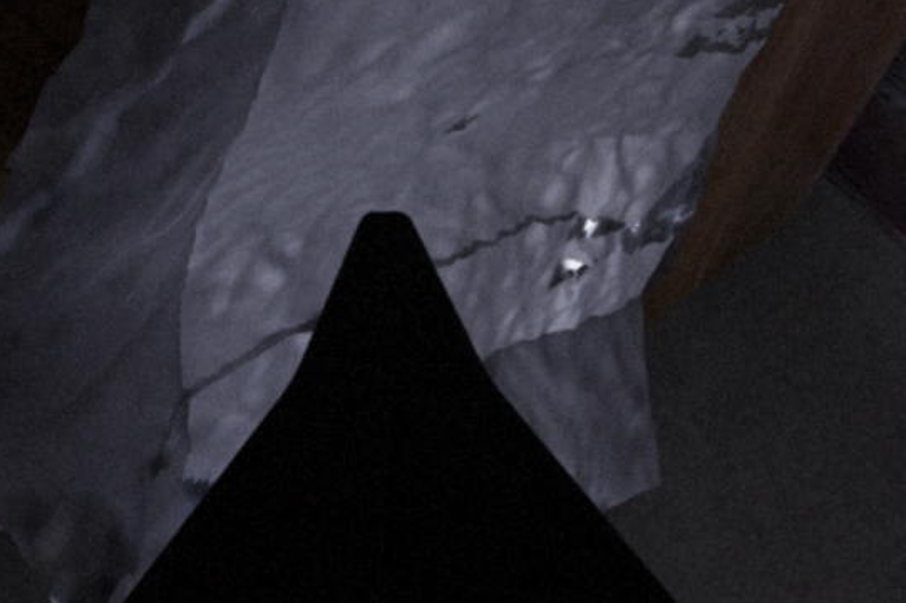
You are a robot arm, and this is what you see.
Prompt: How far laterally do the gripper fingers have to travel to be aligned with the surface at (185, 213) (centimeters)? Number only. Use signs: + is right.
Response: -3.4

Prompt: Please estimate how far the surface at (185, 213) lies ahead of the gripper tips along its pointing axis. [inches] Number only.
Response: 1.8

